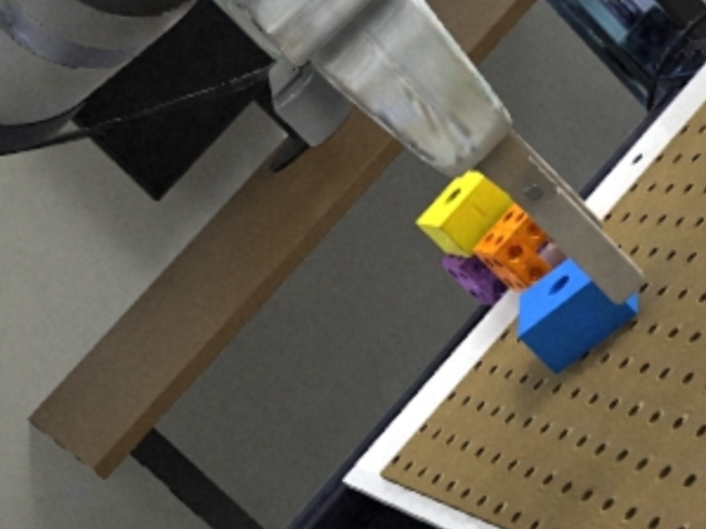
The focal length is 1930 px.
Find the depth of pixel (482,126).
78.2 cm

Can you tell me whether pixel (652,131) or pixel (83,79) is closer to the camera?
pixel (83,79)

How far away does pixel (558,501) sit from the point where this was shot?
96.1 cm

